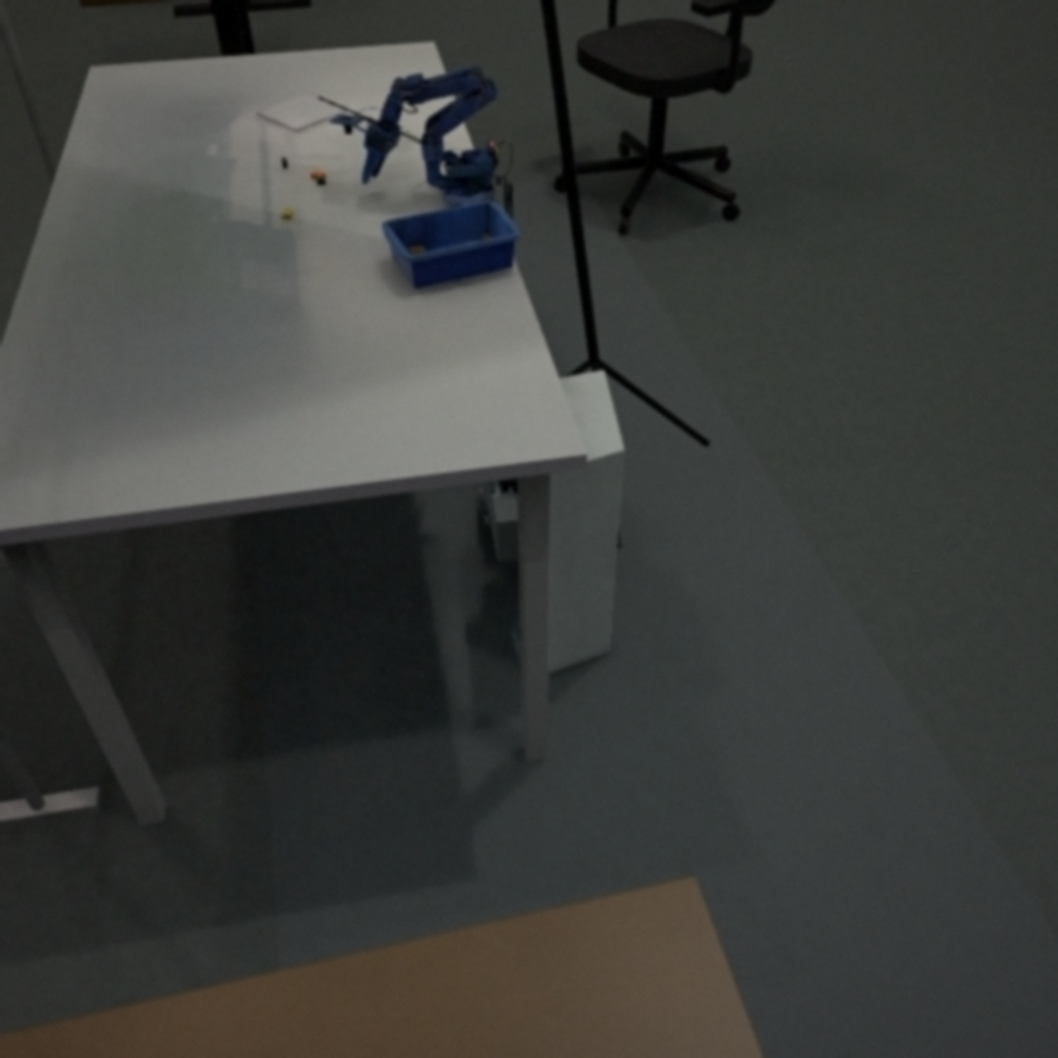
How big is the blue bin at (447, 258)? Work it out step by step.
Physical span: about 21.2 cm
Edges: (391, 257), (517, 229)
Span in the image = sqrt((517 - 391)^2 + (257 - 229)^2) = 129 px
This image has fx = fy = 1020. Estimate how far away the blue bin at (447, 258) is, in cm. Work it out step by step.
Depth = focal length * physical span / span in the image = 1020 * 21.2 / 129 = 167.6 cm
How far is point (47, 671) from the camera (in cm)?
202.2
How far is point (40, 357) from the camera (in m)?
1.51
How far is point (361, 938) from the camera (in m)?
1.63
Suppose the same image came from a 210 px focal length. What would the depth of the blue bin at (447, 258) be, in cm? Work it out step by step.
Depth = focal length * physical span / span in the image = 210 * 21.2 / 129 = 34.5 cm
